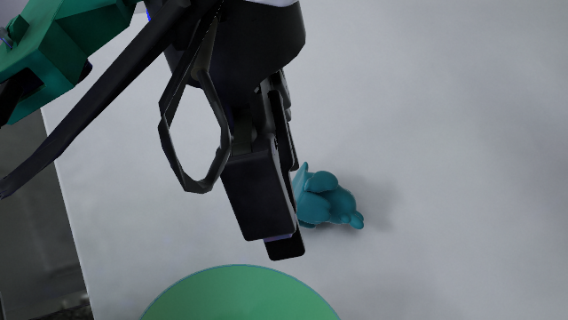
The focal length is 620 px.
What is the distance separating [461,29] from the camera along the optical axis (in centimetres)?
80.7

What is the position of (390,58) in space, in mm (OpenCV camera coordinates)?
(129, -122, 748)

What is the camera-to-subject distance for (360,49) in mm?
751

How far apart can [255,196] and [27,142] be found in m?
0.62

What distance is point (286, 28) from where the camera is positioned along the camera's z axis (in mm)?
299

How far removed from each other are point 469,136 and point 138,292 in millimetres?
388

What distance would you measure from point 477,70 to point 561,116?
11.0cm

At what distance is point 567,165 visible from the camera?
0.67 m

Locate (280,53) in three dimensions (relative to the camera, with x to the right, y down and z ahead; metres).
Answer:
(-0.002, -0.051, 0.300)

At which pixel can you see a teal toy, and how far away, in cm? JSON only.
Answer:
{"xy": [331, 198], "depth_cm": 54.3}

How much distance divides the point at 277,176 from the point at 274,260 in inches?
3.61

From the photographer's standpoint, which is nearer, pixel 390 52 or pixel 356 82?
pixel 356 82

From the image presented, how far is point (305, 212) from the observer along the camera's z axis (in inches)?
20.98

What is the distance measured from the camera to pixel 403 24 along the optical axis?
2.615 ft

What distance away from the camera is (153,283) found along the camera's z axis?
51.0cm

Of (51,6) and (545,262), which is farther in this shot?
(545,262)

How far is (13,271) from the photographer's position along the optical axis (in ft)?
3.36

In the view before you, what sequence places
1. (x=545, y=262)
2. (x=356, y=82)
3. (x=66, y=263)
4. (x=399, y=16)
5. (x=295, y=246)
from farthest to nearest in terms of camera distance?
1. (x=66, y=263)
2. (x=399, y=16)
3. (x=356, y=82)
4. (x=545, y=262)
5. (x=295, y=246)
